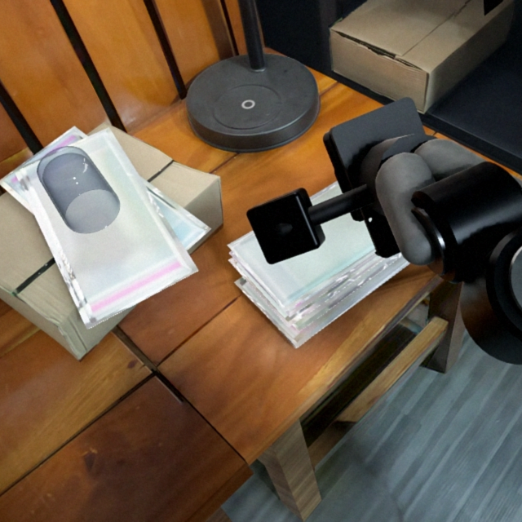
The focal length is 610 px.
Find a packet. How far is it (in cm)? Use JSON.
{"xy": [92, 272], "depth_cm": 52.1}
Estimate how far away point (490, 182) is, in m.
0.331
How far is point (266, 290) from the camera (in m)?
0.560
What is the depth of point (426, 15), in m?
0.797
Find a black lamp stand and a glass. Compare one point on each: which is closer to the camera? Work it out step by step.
Black lamp stand: pixel (218, 100), depth: about 74.4 cm
Glass: pixel (76, 174), depth: about 49.4 cm
Comparison: 49.4 < 74.4
Answer: glass
